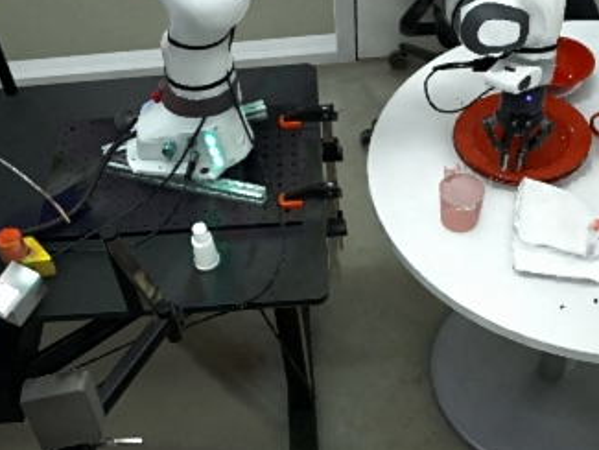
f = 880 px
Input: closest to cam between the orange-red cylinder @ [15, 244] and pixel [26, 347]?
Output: The orange-red cylinder @ [15, 244].
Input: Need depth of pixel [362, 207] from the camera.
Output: 2.69 m.
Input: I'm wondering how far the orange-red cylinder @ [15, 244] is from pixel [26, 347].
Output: 0.52 m.
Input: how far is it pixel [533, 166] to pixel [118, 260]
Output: 0.85 m.
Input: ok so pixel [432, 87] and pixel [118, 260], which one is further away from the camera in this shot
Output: Pixel [432, 87].
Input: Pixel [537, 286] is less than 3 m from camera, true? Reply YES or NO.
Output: YES.
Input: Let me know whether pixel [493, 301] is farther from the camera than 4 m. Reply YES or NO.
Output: NO.
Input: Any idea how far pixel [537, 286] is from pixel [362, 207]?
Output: 1.21 m.
